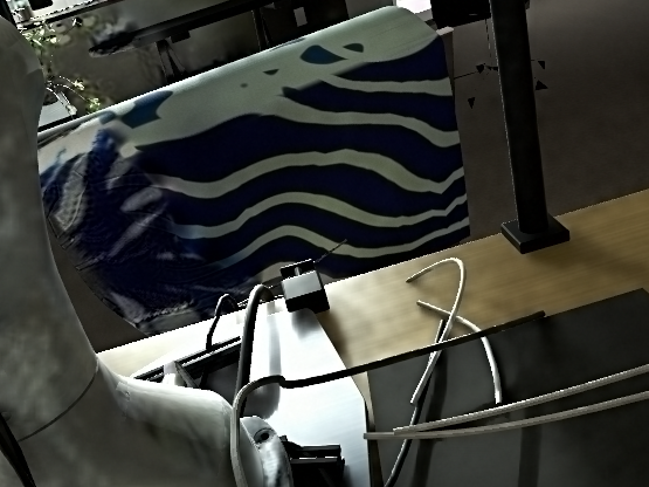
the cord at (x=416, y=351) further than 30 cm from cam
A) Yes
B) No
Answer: A
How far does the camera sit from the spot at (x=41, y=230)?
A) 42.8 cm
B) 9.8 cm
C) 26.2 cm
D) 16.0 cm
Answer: A
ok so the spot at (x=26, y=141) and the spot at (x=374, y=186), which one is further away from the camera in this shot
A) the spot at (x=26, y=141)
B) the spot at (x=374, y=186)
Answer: B
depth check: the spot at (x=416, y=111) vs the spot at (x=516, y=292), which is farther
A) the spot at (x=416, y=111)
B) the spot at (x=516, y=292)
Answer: A
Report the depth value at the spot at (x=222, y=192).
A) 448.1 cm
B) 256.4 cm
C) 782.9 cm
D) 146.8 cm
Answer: D
